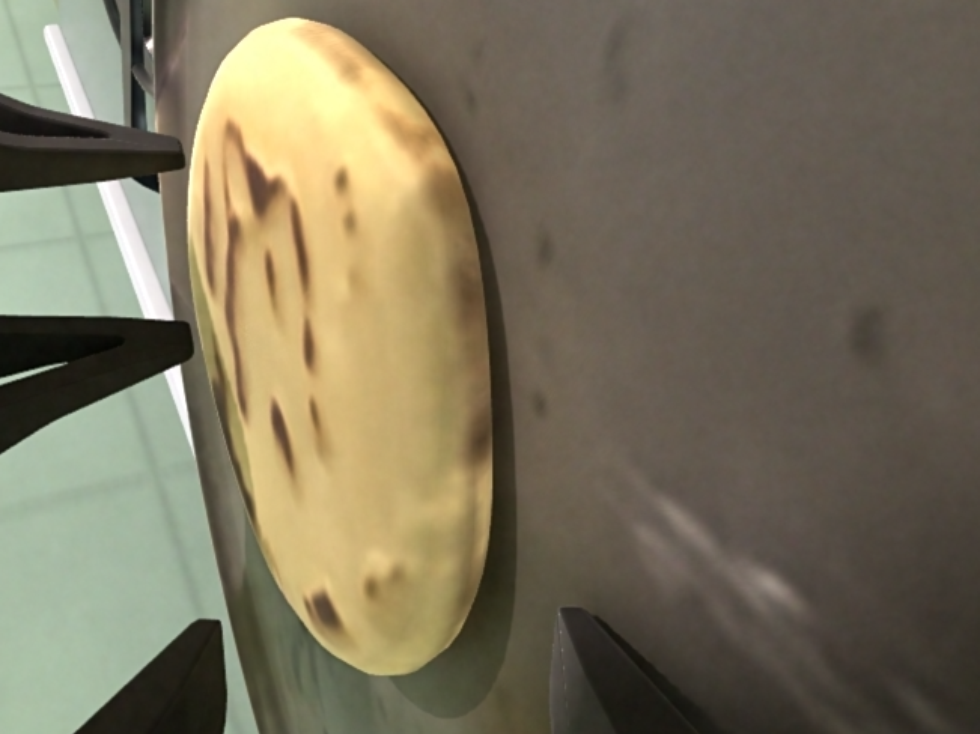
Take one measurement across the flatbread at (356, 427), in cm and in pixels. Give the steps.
Actual span ≈ 9.6 cm
Edges: (298, 18), (392, 675)
Span in the image = √((392 - 298)² + (675 - 18)²) = 664 px
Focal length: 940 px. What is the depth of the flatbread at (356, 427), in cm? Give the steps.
Depth = focal length × actual span / span in the image = 940 × 9.6 / 664 = 13.6 cm
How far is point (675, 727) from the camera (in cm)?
7.9
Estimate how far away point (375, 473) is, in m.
0.12
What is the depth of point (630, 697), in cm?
8.4
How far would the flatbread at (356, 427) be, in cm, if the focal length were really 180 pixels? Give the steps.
Depth = focal length × actual span / span in the image = 180 × 9.6 / 664 = 2.6 cm
